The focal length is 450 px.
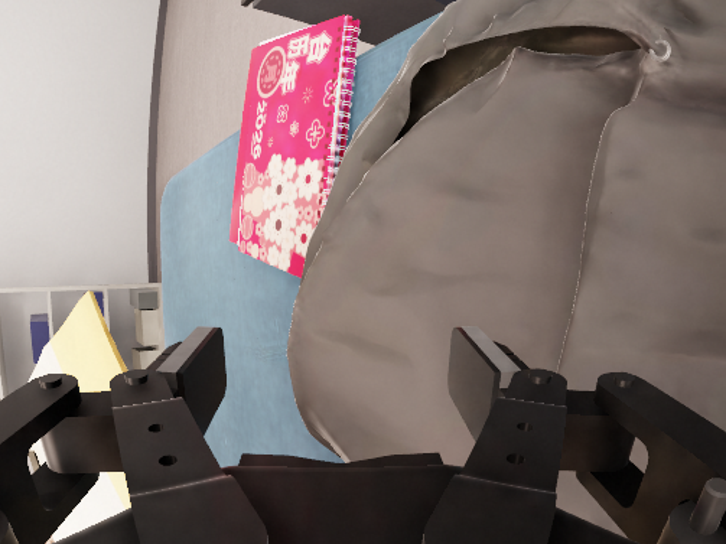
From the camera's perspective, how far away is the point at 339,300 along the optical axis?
0.233m

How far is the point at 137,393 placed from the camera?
0.078 metres

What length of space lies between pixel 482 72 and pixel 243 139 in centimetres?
28.9

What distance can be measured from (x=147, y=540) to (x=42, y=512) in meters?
0.051

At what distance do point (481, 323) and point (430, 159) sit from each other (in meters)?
0.083

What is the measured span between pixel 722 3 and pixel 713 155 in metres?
0.060

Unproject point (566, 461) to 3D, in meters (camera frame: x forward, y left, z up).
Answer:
(0.084, -0.044, -0.040)

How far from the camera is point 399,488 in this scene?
2.24 inches

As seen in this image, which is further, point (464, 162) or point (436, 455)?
point (464, 162)

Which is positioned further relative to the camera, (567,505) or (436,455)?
(567,505)

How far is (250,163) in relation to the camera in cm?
41.7

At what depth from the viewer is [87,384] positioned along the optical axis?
21.4cm

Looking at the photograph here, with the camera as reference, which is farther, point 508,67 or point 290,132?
point 290,132

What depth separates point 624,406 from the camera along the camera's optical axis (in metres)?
0.075

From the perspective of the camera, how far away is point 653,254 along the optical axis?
0.146m

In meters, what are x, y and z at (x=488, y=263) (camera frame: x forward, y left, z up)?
(0.212, -0.060, 0.004)

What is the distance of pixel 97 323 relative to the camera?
8.53 inches
